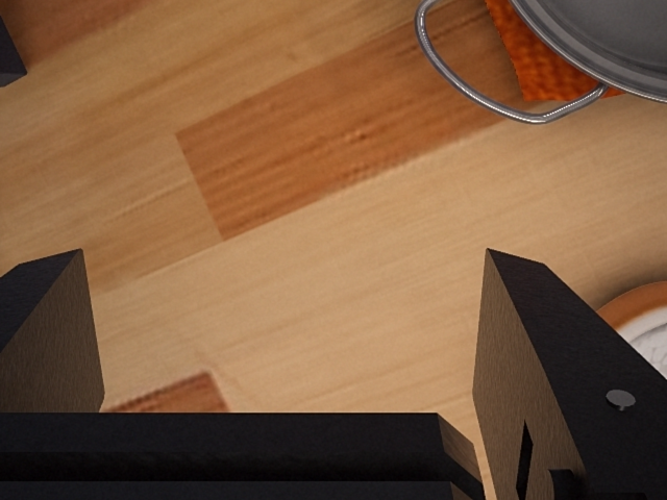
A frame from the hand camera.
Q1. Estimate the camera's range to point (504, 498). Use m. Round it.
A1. 0.10

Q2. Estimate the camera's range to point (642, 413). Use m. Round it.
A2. 0.07

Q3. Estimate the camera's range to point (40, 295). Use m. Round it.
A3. 0.10

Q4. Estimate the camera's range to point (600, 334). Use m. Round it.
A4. 0.09

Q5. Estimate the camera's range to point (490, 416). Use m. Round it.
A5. 0.11

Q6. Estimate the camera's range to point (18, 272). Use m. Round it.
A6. 0.10

